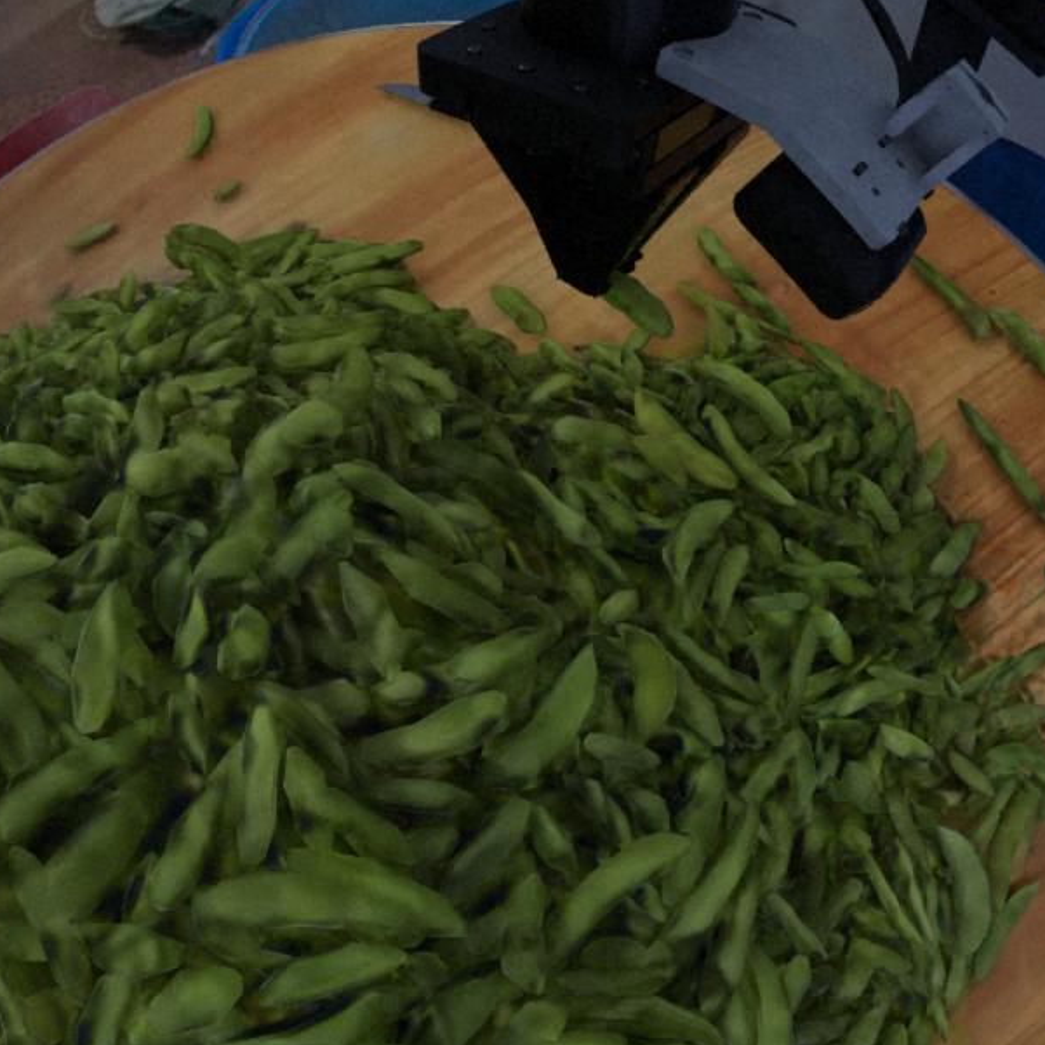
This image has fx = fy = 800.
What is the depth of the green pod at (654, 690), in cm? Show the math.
True span ≈ 3.0 cm
Edges: (646, 633), (659, 724)
Span in pixels = √((659 - 646)² + (724 - 633)²) = 92 px
Distance = focal length · true span / span in pixels = 800 · 3.0 / 92 = 26.1 cm
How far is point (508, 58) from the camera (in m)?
0.164
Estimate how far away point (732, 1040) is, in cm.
21.2
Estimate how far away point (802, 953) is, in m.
0.236
